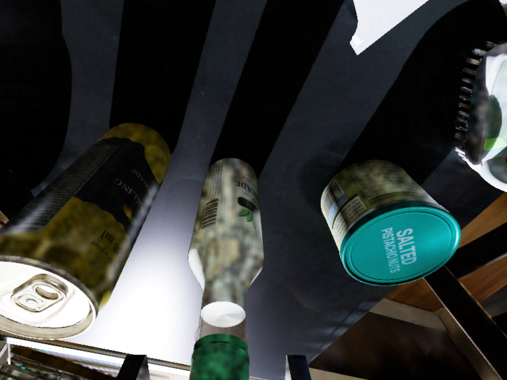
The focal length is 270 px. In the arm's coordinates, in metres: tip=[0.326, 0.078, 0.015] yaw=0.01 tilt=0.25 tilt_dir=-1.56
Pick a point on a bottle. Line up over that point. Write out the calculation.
Bottle: at (237, 253)
Spot straight below the gripper: (221, 305)
Gap right in the picture: about 0.008 m
Gap up in the picture: about 0.008 m
Picture right, in the arm's axes = (cos(yaw), sin(yaw)) = (cos(0.01), sin(0.01)) = (1.000, 0.010)
Picture up, in the arm's axes = (-sin(yaw), cos(yaw)) = (-0.010, 1.000)
Move = gap right * picture right + gap up * picture up = 0.008 * (1.000, 0.010) + 0.008 * (-0.010, 1.000) = (0.008, 0.008) m
Goal = tip + move = (0.326, 0.078) + (0.008, 0.008) = (0.334, 0.086) m
Distance to move = sqrt(0.008^2 + 0.008^2) = 0.011 m
Lined up to begin with (within 0.02 m)? 0.011 < 0.02, so yes
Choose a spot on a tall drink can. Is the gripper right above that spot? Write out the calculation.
Tall drink can: at (53, 259)
Spot straight below the gripper: (221, 305)
Gap right in the picture: about -0.064 m
Gap up in the picture: about 0.043 m
Picture right, in the arm's axes = (cos(yaw), sin(yaw)) = (cos(0.01), sin(0.01)) = (1.000, 0.010)
Picture up, in the arm's axes = (-sin(yaw), cos(yaw)) = (-0.010, 1.000)
Move = gap right * picture right + gap up * picture up = -0.064 * (1.000, 0.010) + 0.043 * (-0.010, 1.000) = (-0.064, 0.042) m
Goal = tip + move = (0.326, 0.078) + (-0.064, 0.042) = (0.262, 0.120) m
Distance to move = sqrt((-0.064)^2 + 0.042^2) = 0.077 m
Lined up (within 0.02 m)? 0.077 >= 0.02, so no
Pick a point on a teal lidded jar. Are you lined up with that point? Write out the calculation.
Teal lidded jar: at (346, 192)
Spot straight below the gripper: (221, 305)
Gap right in the picture: about 0.099 m
Gap up in the picture: about -0.004 m
Picture right, in the arm's axes = (cos(yaw), sin(yaw)) = (cos(0.01), sin(0.01)) = (1.000, 0.010)
Picture up, in the arm's axes = (-sin(yaw), cos(yaw)) = (-0.010, 1.000)
Move = gap right * picture right + gap up * picture up = 0.099 * (1.000, 0.010) + (-0.004) * (-0.010, 1.000) = (0.099, -0.003) m
Goal = tip + move = (0.326, 0.078) + (0.099, -0.003) = (0.425, 0.075) m
Distance to move = sqrt(0.099^2 + (-0.003)^2) = 0.099 m
Lined up (within 0.02 m)? 0.099 >= 0.02, so no
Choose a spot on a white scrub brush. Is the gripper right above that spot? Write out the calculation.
White scrub brush: at (504, 71)
Spot straight below the gripper: (221, 305)
Gap right in the picture: about 0.182 m
Gap up in the picture: about 0.092 m
Picture right, in the arm's axes = (cos(yaw), sin(yaw)) = (cos(0.01), sin(0.01)) = (1.000, 0.010)
Picture up, in the arm's axes = (-sin(yaw), cos(yaw)) = (-0.010, 1.000)
Move = gap right * picture right + gap up * picture up = 0.182 * (1.000, 0.010) + 0.092 * (-0.010, 1.000) = (0.181, 0.094) m
Goal = tip + move = (0.326, 0.078) + (0.181, 0.094) = (0.507, 0.172) m
Distance to move = sqrt(0.181^2 + 0.094^2) = 0.204 m
Lined up (within 0.02 m)? 0.204 >= 0.02, so no
